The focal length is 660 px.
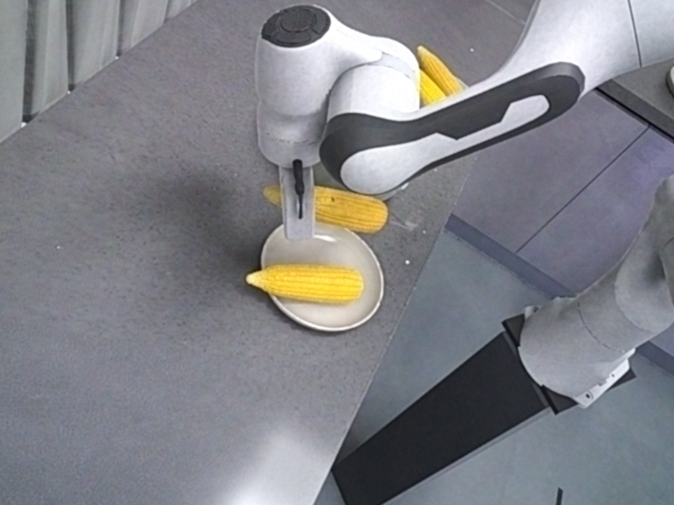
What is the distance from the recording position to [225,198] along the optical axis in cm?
104.8

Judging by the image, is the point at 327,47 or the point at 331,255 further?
the point at 331,255

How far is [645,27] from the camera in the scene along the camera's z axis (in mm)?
561

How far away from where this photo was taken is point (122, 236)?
37.18 inches

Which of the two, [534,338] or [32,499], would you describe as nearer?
[32,499]

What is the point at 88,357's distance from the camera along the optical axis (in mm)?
835

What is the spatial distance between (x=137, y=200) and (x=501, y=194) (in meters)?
1.42

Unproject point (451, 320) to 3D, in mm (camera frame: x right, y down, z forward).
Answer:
(381, 226, 2177)

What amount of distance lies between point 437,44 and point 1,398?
116.6cm

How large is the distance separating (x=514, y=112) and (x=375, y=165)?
138mm

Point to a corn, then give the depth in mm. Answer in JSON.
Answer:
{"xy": [366, 207], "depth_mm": 917}

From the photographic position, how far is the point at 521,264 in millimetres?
2362

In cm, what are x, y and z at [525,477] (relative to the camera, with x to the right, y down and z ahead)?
(55.8, 66.8, 195.5)

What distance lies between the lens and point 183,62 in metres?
1.18

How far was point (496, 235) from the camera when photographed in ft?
7.38

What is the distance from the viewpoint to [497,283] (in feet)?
7.70

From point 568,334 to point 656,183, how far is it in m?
1.08

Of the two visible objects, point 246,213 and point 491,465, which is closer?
point 246,213
